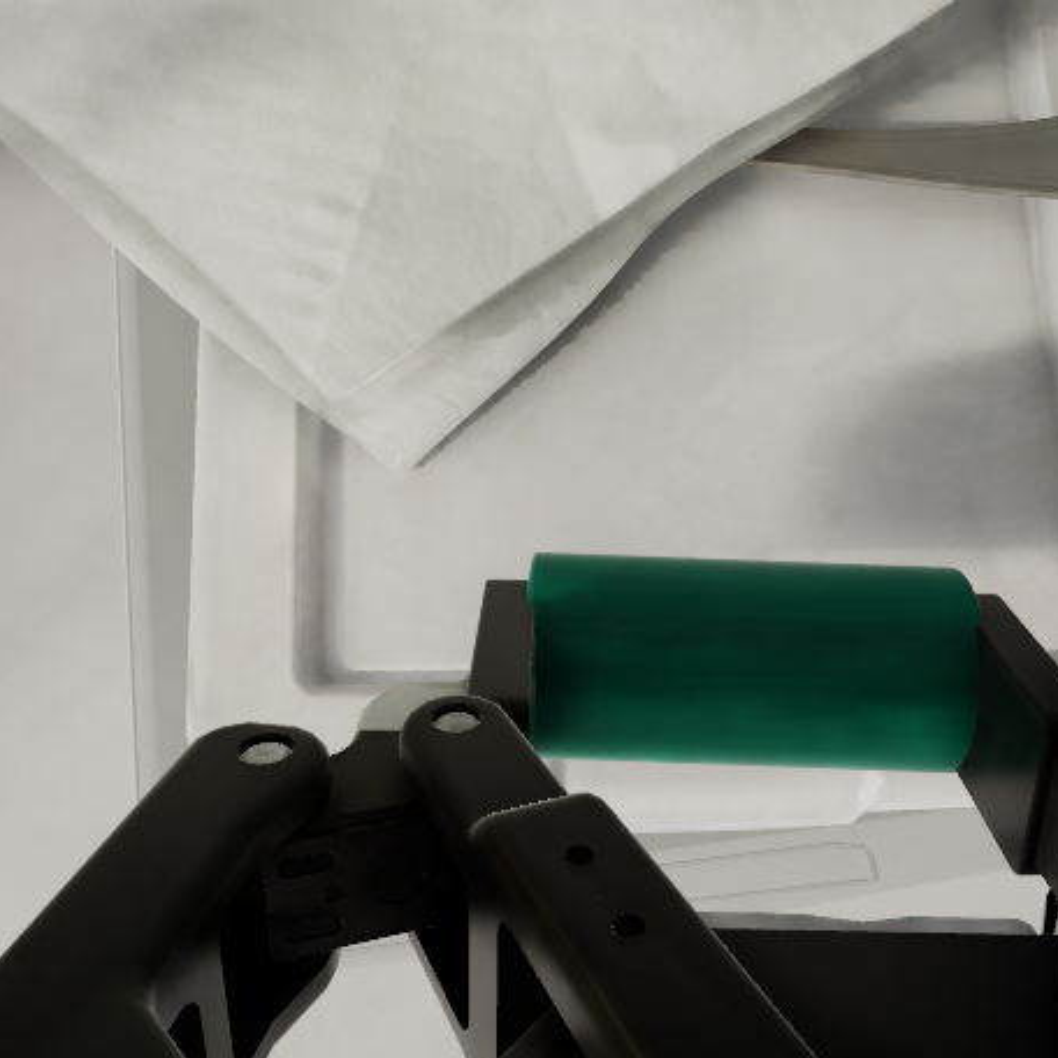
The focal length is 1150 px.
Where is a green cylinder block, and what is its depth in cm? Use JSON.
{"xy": [790, 632], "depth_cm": 15.1}
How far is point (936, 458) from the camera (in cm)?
23.8
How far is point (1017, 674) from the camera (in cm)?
13.9
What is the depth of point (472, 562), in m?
0.234
